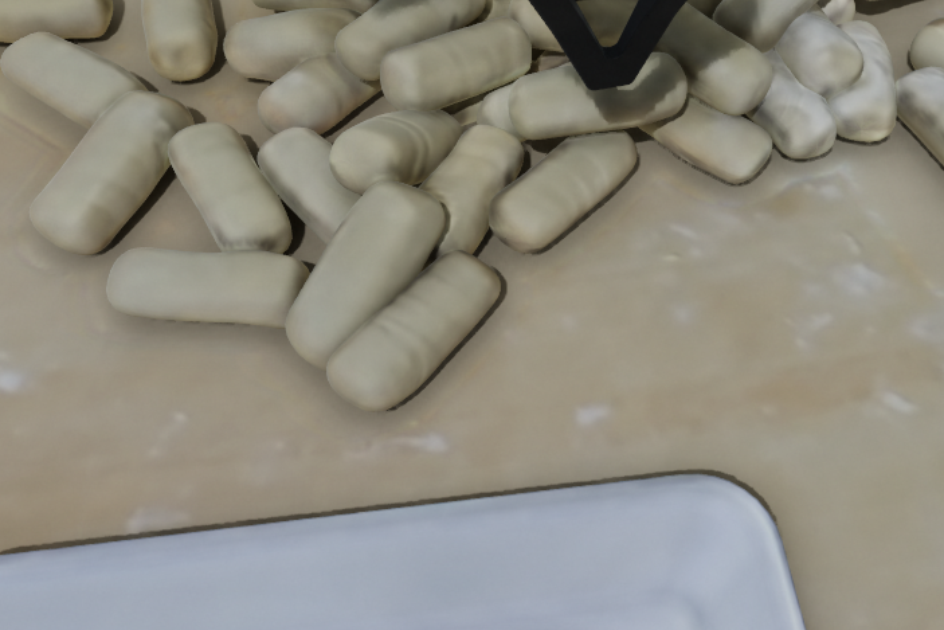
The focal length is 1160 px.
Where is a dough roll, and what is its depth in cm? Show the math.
Pixel: (394, 344)
Opposite edges: (345, 400), (484, 261)
Size in pixels = sqrt((484 - 345)^2 + (400 - 261)^2) = 197 px
True size: about 6.5 cm
Depth = focal length * true size / size in pixels = 1160 * 6.5 / 197 = 38.3 cm
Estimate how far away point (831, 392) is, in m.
0.379
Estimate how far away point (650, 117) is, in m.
0.422
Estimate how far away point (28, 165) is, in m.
0.445
